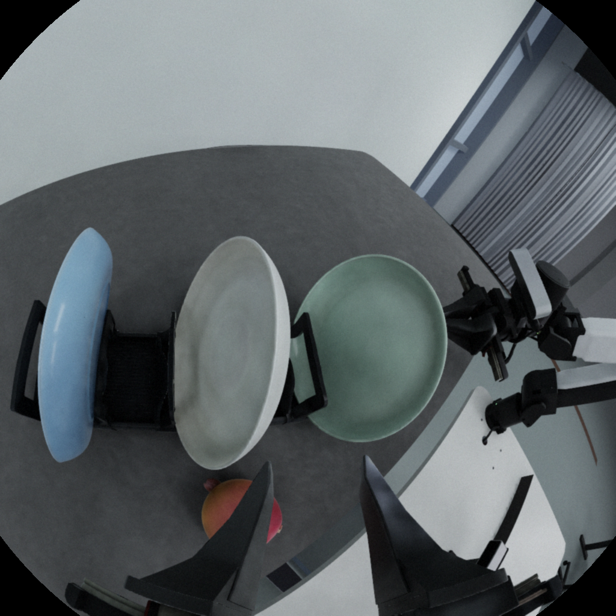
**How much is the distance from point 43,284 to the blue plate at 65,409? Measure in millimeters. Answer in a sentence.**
The distance is about 312 mm.

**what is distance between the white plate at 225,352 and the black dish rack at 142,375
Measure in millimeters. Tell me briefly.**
Around 123 mm, point to point.

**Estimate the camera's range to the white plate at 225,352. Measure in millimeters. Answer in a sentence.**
The depth is 226 mm.

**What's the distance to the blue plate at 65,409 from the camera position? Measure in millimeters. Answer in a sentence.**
That's 96 mm.

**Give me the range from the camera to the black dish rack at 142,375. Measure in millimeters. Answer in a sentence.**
The depth is 253 mm.

